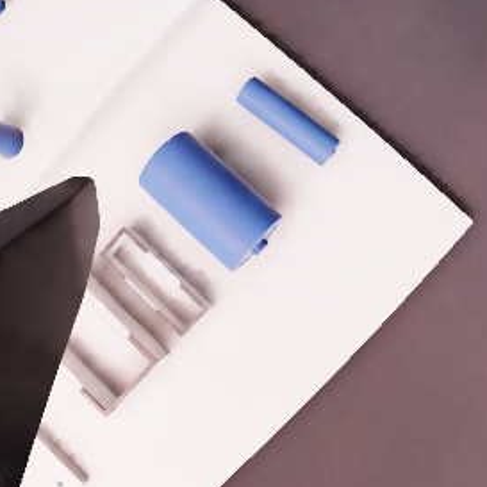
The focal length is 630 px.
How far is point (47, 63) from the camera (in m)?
0.293
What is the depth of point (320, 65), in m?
0.299
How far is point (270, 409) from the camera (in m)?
0.283
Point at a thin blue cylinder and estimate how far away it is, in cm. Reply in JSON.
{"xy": [270, 104], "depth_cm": 27.8}
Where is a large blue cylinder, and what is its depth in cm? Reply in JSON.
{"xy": [216, 223], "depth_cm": 25.9}
